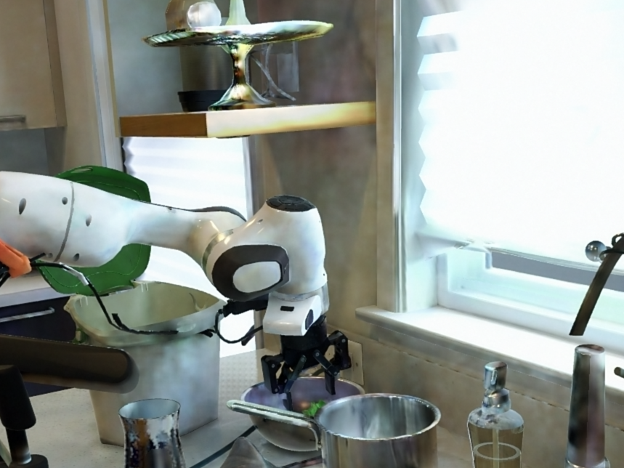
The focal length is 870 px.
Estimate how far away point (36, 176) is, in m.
1.105
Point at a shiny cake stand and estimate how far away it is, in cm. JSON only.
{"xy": [229, 37], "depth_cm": 137.6}
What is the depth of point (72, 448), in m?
1.442
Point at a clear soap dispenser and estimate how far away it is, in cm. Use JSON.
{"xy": [505, 445], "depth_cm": 110.9}
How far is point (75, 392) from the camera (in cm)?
172.9
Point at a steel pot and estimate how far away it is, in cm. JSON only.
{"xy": [387, 461], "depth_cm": 113.5}
